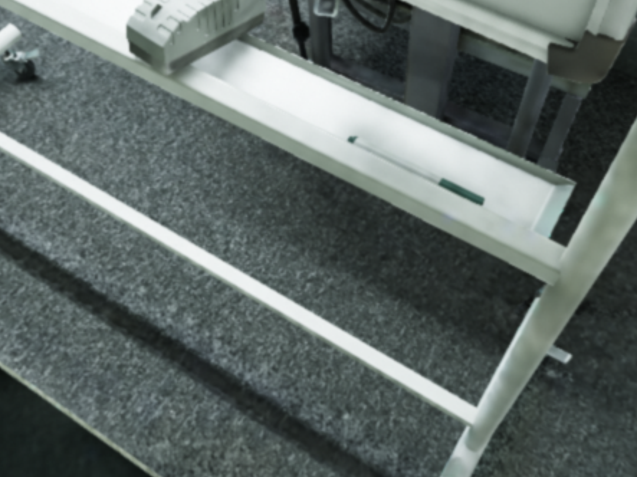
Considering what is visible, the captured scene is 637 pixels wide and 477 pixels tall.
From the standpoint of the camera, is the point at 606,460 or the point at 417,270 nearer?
the point at 606,460

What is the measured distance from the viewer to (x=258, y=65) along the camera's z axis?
0.692 m

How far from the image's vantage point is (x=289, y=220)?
4.486 feet

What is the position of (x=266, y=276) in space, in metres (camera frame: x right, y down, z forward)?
(-0.097, 0.071, 1.310)

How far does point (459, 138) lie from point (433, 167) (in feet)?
0.134

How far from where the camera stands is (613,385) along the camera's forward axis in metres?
1.177

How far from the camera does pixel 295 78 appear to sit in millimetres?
681

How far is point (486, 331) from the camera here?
4.055 ft

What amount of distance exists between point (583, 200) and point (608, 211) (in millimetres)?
985

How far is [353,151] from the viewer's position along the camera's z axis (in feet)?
1.973

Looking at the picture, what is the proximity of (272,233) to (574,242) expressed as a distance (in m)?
0.901

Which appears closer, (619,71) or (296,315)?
(296,315)

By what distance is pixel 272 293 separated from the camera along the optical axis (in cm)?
105.9

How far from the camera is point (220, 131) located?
58.45 inches

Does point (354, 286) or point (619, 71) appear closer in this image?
point (354, 286)

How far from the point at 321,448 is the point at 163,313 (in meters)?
0.380

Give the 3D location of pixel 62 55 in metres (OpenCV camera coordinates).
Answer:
(-0.608, -0.437, 1.616)
